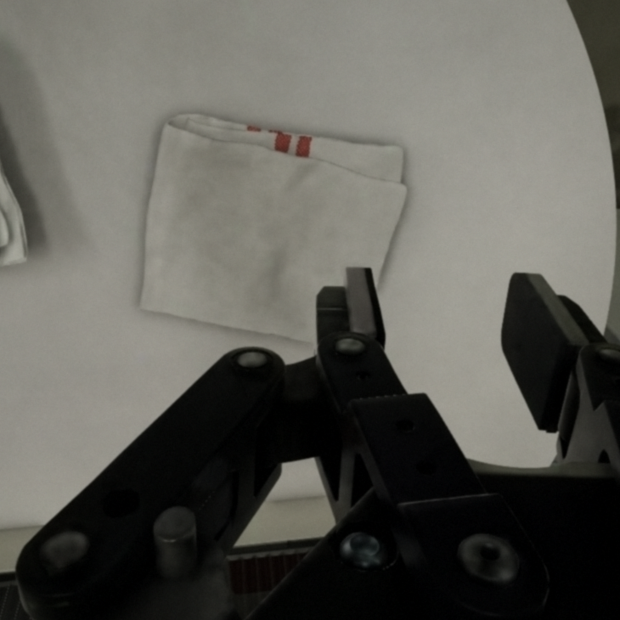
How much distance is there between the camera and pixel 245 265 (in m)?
0.48

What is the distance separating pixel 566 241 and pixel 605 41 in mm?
849

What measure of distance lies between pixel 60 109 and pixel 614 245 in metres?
0.41

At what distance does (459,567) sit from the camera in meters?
0.07

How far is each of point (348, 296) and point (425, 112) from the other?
339 mm

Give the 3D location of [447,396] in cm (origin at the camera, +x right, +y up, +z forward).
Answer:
(11.7, -7.4, 57.4)

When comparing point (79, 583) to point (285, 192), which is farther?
point (285, 192)

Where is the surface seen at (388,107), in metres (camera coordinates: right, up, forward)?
(0.052, 0.135, 0.447)

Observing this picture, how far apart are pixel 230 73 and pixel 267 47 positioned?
29 millimetres

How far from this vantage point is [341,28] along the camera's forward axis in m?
0.42

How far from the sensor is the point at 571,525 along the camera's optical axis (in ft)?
0.29

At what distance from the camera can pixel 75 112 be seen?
42.3 cm

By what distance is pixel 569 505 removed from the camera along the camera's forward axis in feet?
0.30

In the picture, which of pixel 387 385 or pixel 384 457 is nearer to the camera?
pixel 384 457

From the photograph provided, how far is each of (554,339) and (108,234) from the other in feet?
1.26

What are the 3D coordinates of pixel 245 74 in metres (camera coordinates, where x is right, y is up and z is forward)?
(-0.041, 0.150, 0.425)

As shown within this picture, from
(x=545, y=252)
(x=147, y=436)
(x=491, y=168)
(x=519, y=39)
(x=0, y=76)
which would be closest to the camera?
(x=147, y=436)

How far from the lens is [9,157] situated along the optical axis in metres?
0.43

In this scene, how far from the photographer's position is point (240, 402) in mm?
107

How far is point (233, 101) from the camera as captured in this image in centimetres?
43.2

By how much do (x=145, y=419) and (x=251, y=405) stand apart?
462 millimetres

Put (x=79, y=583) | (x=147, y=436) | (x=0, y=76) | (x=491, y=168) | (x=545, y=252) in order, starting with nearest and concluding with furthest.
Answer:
(x=79, y=583) → (x=147, y=436) → (x=0, y=76) → (x=491, y=168) → (x=545, y=252)

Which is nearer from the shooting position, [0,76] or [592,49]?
[0,76]
